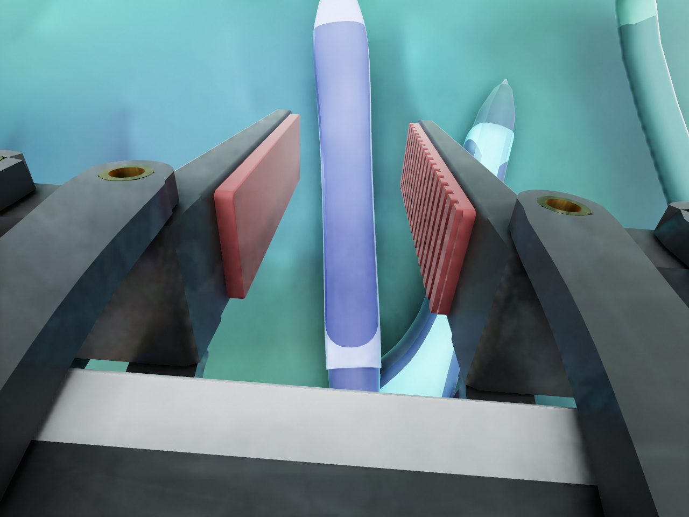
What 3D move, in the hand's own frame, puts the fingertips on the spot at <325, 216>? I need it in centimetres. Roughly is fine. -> left 1 cm, down 3 cm, forward 1 cm
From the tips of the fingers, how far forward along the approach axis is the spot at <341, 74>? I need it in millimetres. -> 40 mm
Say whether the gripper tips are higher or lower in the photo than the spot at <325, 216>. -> higher
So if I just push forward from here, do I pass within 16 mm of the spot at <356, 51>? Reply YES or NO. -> NO
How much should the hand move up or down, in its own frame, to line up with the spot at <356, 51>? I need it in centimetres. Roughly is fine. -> up 3 cm
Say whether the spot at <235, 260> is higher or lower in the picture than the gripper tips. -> lower
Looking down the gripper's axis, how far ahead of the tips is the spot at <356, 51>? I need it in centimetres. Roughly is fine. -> 4 cm
